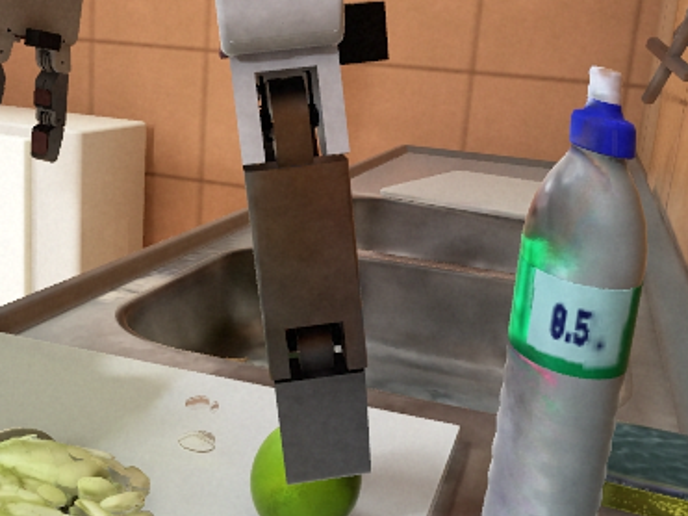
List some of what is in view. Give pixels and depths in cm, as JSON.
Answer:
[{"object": "wall tap handle", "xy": [664, 73], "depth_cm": 62.3}, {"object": "plastic bottle", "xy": [572, 210], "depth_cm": 34.8}]

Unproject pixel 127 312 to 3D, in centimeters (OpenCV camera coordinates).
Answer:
(-19.2, 4.8, 71.6)

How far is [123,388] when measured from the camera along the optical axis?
20.93 inches

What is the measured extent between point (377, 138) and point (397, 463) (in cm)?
161.9

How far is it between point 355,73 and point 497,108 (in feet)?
1.182

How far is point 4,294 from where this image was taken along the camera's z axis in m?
1.986

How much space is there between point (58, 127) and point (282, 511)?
0.908 meters

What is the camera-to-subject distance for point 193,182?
7.240ft

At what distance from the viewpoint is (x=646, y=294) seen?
90.6cm

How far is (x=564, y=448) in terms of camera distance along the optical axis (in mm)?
372

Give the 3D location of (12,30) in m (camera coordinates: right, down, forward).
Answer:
(-0.422, -0.289, 1.019)

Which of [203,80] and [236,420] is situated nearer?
[236,420]

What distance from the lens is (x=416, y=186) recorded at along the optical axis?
1425 millimetres

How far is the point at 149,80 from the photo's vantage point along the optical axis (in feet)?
7.148

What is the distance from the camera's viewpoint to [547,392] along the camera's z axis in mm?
367

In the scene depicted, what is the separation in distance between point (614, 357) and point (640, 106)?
1626mm

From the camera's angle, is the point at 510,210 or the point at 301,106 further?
the point at 510,210

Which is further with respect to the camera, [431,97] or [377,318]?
[431,97]
